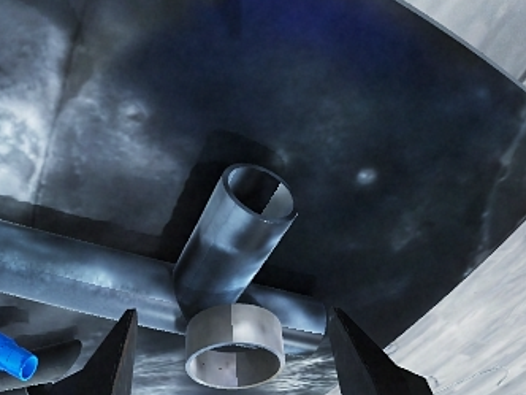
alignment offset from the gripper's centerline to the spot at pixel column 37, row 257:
3.1 inches to the left; 1.0 inches down
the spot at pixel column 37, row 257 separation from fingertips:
4.2 inches
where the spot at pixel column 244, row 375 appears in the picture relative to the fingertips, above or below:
below
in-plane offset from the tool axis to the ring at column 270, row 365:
0.9 inches to the right; 3.2 inches down
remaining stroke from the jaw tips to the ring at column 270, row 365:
2.4 inches
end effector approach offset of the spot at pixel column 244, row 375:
2.5 inches
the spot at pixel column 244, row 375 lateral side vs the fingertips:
right
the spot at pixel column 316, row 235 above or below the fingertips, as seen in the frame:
above
